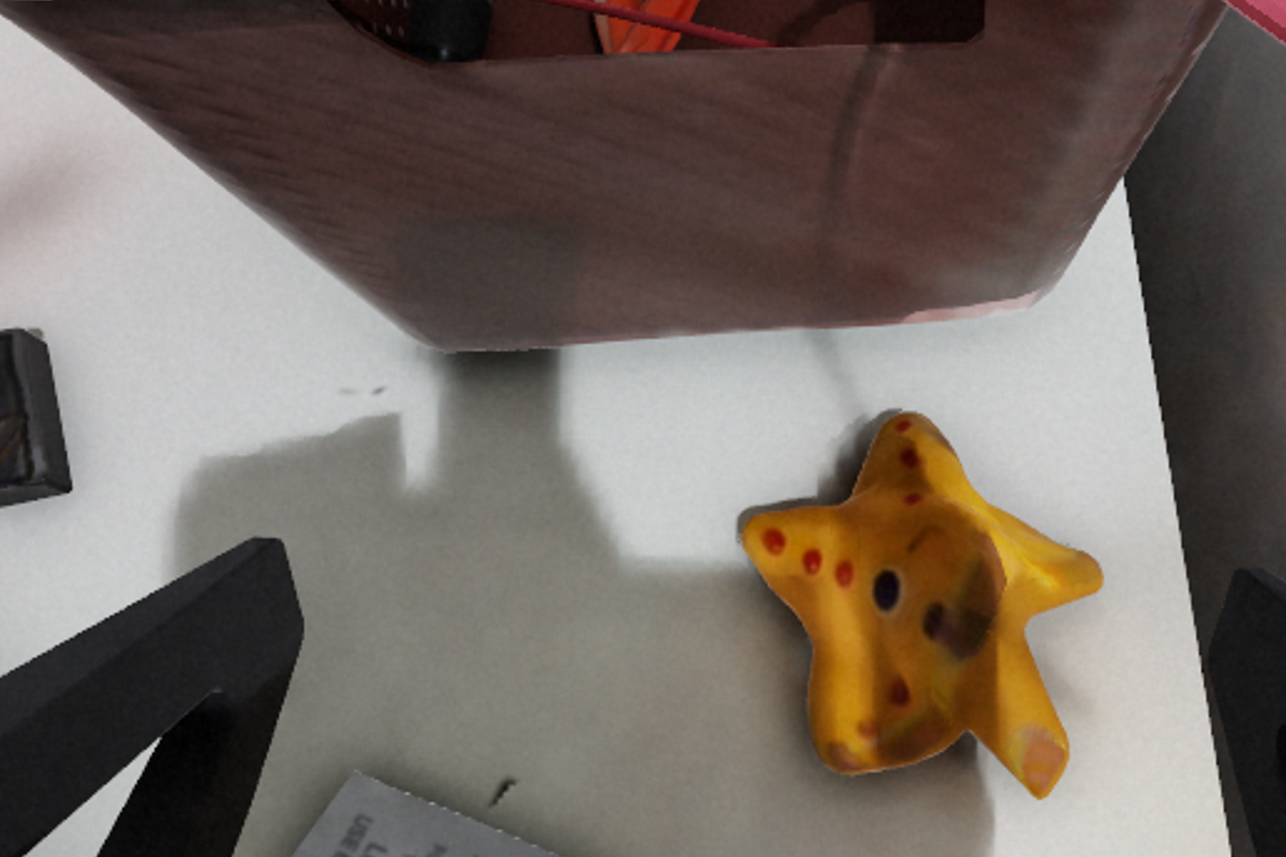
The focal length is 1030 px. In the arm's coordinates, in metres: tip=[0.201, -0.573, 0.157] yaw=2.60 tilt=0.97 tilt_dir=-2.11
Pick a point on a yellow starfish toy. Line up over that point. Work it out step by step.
Yellow starfish toy: pixel (883, 581)
Going straight down, the gripper lands at: (753, 699)
Error right in the image ≈ 0.024 m
Error up in the image ≈ 0.019 m
Image right, in the arm's axes = (cos(yaw), sin(yaw)) = (cos(2.60), sin(2.60)) = (-0.857, 0.516)
Image up, in the arm's axes = (-sin(yaw), cos(yaw)) = (-0.516, -0.857)
Move = error right × image right + error up × image up = 0.024 × (-0.857, 0.516) + 0.019 × (-0.516, -0.857) = (-0.030, -0.004) m
Target = tip + move = (0.201, -0.573) + (-0.030, -0.004) = (0.171, -0.577) m
Distance to move = √((-0.030)² + (-0.004)²) = 0.030 m
Lined up before the move (within 0.02 m)? 0.030 ≥ 0.02, so no
